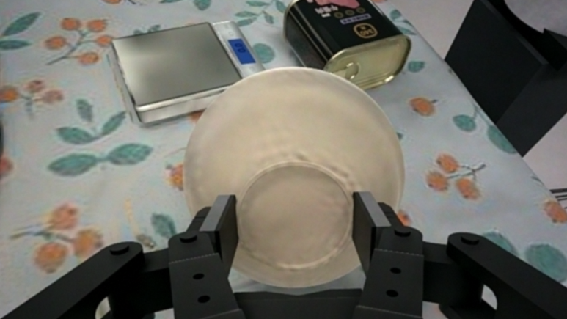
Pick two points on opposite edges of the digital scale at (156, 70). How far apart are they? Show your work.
Real size ≈ 12.5 cm
Opposite edges: (124, 82), (252, 50)
Apparent size = √((252 - 124)² + (82 - 50)²) = 132 px
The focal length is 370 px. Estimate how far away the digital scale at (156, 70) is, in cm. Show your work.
Depth = focal length · real size / apparent size = 370 · 12.5 / 132 = 35.0 cm
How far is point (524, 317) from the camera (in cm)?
8.2
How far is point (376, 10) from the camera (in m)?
0.35
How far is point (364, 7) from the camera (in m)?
0.35
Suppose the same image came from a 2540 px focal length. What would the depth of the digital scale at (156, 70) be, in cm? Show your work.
Depth = focal length · real size / apparent size = 2540 · 12.5 / 132 = 240.5 cm
